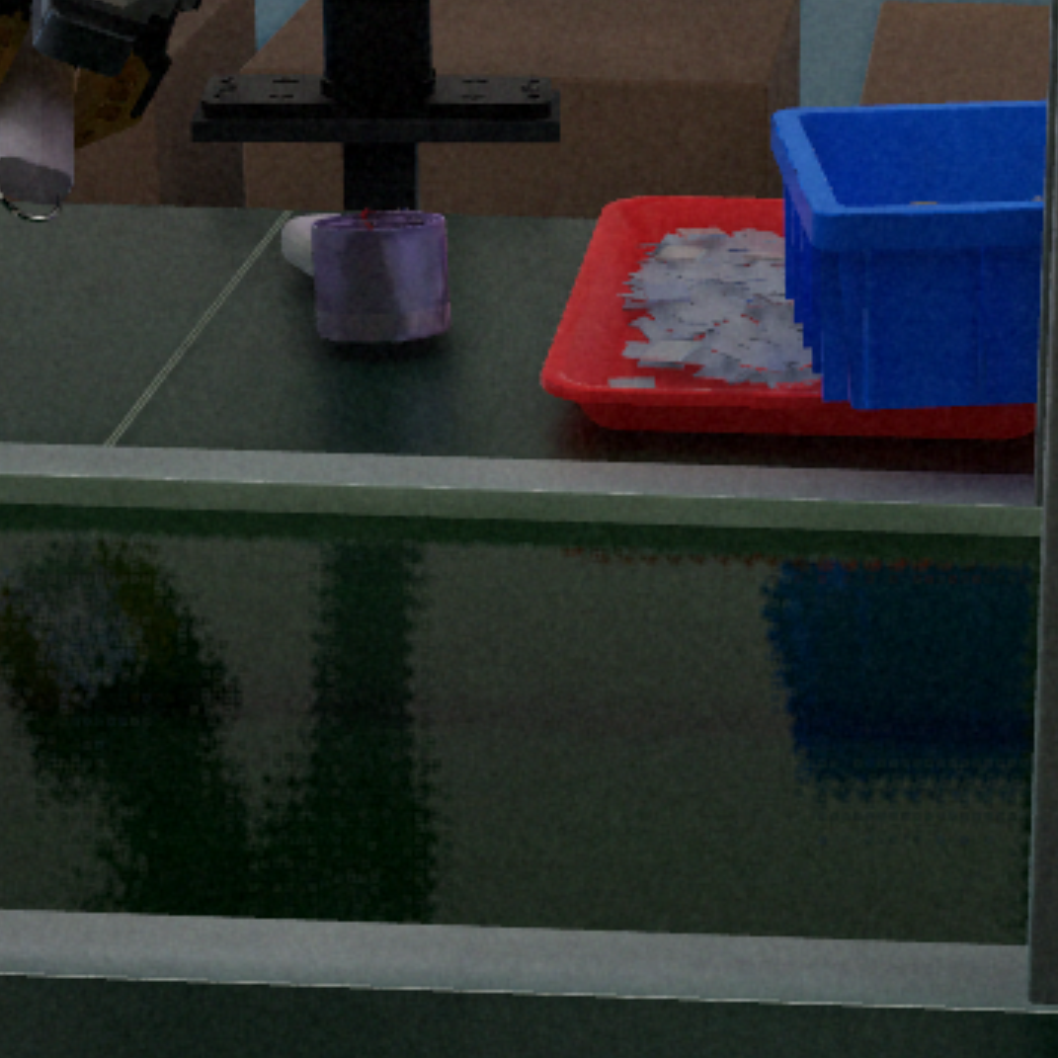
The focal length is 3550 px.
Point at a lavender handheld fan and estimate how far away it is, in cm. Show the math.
Position in the image: (395, 262)
Opposite edges: (314, 279), (446, 271)
Apparent size = sqrt((446 - 314)^2 + (279 - 271)^2) = 132 px
True size ≈ 6.2 cm
Depth = focal length * true size / apparent size = 3550 * 6.2 / 132 = 166.7 cm
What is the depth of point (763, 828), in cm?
123.5
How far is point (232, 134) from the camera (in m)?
2.035
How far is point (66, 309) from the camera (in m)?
1.749
